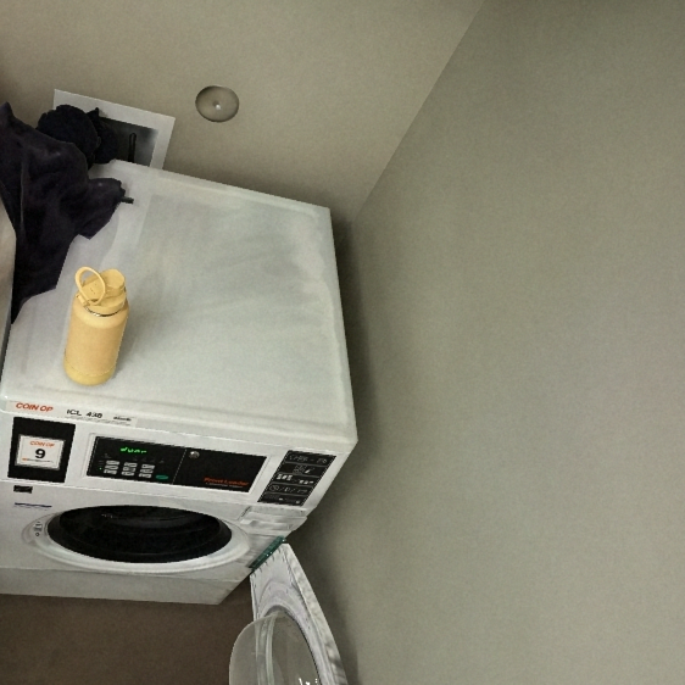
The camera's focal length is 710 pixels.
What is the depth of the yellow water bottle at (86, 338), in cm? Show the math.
Physical span ~ 8.7 cm
Edges: (68, 335), (120, 344)
Apparent span = sqrt((120 - 68)**2 + (344 - 335)**2) = 53 px
Depth = focal length * physical span / apparent span = 710 * 8.7 / 53 = 116.5 cm
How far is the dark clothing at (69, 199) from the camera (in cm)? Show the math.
Physical span ~ 24.5 cm
Edges: (6, 213), (122, 188)
Apparent span = sqrt((122 - 6)**2 + (213 - 188)**2) = 119 px
Depth = focal length * physical span / apparent span = 710 * 24.5 / 119 = 146.2 cm
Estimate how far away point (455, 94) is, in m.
1.57
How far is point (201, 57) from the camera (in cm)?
157.2
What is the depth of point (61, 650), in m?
2.09
